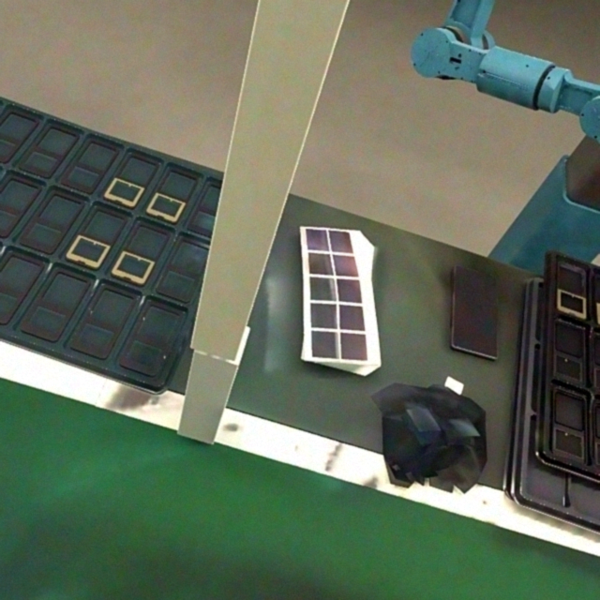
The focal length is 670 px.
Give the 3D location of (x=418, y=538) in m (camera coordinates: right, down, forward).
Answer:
(0.141, 0.284, 0.800)

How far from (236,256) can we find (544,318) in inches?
25.08

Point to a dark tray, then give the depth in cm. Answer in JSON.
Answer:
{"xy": [590, 325], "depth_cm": 100.1}

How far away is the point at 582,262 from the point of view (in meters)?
1.074

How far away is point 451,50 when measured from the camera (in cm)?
102.8

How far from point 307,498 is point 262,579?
107mm

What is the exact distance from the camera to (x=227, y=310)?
1.902ft

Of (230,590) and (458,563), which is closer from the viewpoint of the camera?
(230,590)

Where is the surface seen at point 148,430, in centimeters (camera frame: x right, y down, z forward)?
(-18.0, 15.5, 79.7)

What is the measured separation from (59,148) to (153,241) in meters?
0.216

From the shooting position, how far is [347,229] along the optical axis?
105.0 cm

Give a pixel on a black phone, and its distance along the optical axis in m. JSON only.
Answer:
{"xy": [471, 319], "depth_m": 0.994}

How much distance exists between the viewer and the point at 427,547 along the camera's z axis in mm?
796

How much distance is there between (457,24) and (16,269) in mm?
760

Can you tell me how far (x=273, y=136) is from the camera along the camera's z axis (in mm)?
418

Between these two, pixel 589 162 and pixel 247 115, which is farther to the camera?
pixel 589 162

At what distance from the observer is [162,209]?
3.227 ft

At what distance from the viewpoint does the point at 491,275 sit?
106.7 cm

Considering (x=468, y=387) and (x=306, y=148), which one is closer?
(x=468, y=387)
